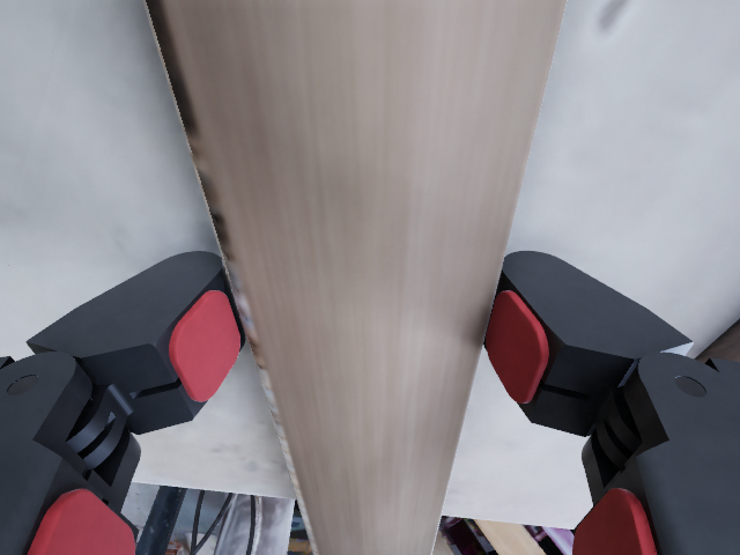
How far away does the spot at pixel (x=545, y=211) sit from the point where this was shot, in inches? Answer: 5.4 in.
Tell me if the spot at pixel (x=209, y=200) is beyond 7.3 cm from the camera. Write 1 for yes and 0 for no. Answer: 1
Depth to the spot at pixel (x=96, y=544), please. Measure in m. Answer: 0.075 m.
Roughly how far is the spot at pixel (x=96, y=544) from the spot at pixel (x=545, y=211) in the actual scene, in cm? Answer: 16.1 cm.
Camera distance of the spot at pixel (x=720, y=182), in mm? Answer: 128 mm.
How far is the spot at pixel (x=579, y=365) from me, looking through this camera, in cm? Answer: 9.8 cm.
